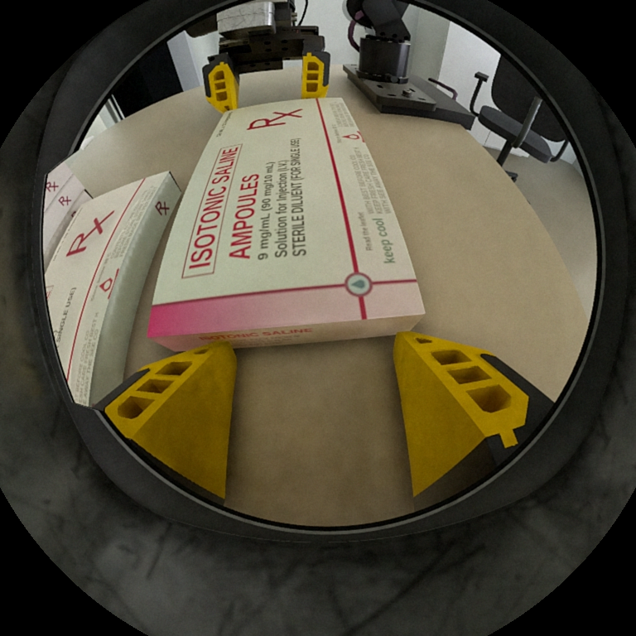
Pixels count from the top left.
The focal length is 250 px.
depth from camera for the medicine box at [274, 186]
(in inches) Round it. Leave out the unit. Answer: 5
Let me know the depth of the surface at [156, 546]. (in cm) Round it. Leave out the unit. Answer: 1
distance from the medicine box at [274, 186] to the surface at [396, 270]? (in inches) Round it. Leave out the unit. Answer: 3
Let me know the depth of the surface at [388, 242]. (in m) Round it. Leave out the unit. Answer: 0.10
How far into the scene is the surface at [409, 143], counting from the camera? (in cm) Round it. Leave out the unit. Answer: 17
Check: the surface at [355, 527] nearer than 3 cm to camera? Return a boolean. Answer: true
